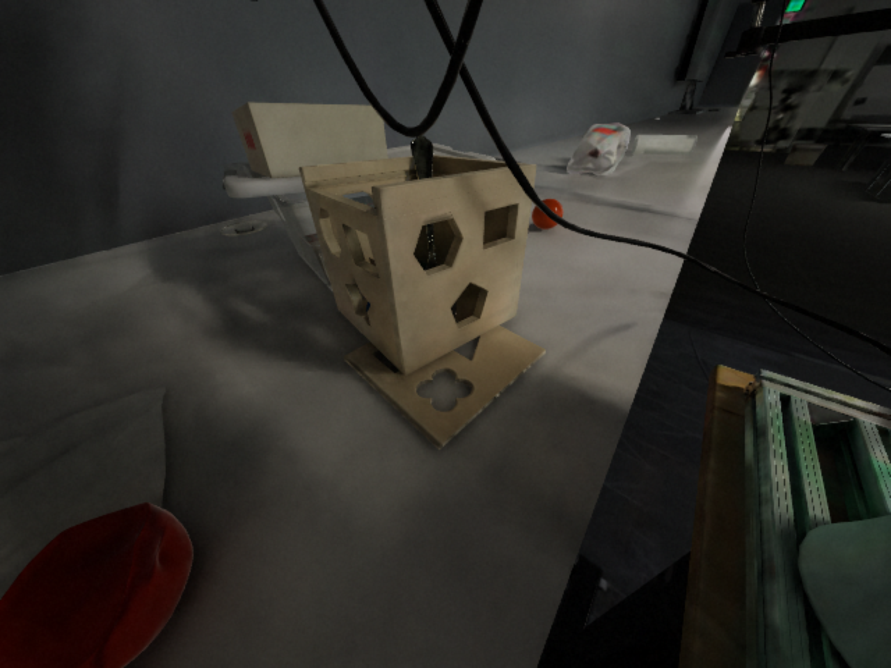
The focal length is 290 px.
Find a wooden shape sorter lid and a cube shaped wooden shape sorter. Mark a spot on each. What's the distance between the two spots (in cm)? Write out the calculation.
Wooden shape sorter lid: at (499, 365), depth ~ 25.4 cm
Cube shaped wooden shape sorter: at (474, 205), depth ~ 20.7 cm
Offset in the image plane ~ 12.1 cm
Depth offset = 25.4 - 20.7 = 4.7 cm
Straight-line distance = sqrt(offset in the image plane**2 + depth offset**2) = sqrt(12.1**2 + 4.7**2) = 13.0 cm
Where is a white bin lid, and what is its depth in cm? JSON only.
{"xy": [247, 183], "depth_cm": 28.1}
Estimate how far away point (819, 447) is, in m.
0.327
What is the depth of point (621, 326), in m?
0.303
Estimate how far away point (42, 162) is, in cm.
41.3
